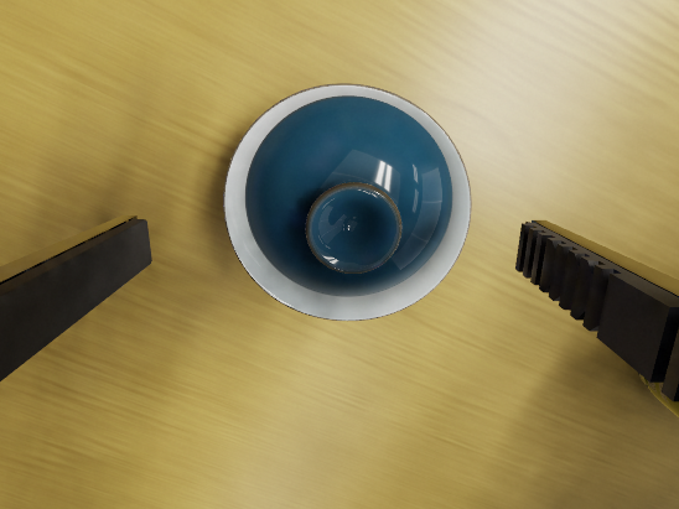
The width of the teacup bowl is 8.4 cm.
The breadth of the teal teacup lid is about 6.9 cm.
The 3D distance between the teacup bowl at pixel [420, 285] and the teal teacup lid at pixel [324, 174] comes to 5.6 cm.
